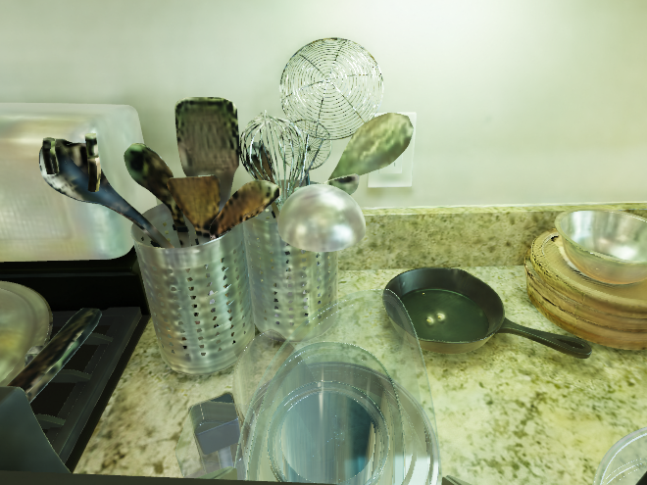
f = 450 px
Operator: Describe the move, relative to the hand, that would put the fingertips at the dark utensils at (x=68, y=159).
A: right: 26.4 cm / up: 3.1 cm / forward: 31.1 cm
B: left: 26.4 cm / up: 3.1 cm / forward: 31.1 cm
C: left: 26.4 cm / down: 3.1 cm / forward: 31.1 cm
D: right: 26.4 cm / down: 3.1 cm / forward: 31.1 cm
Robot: B
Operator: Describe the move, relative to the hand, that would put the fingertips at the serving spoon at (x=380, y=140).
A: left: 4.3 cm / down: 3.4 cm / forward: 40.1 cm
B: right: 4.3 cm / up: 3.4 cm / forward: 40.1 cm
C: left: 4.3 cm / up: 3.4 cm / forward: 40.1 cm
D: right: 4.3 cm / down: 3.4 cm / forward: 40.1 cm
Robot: B
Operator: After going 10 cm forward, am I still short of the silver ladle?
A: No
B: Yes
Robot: B
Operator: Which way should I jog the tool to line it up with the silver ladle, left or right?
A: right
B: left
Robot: B
